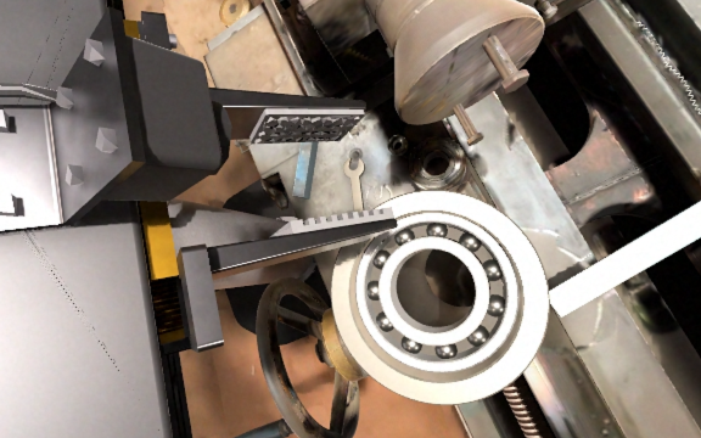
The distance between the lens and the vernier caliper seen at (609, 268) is 27.0 cm.
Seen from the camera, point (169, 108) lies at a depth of 6.5 cm.
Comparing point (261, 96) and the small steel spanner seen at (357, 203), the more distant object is the small steel spanner seen at (357, 203).
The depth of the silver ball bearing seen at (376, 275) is 18.2 cm.
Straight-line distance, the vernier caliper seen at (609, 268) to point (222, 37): 45.6 cm.
